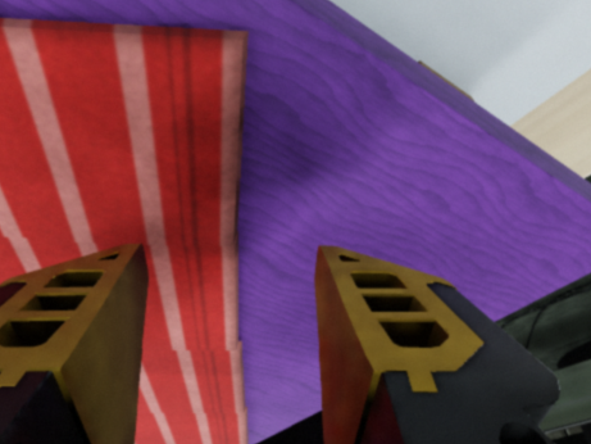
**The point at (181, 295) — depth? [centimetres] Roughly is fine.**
18cm

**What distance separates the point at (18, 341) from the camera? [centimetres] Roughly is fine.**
8cm

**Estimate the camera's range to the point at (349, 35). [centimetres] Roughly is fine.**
12cm

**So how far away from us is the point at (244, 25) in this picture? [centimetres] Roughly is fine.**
11cm

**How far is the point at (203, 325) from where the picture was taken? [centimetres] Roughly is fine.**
20cm

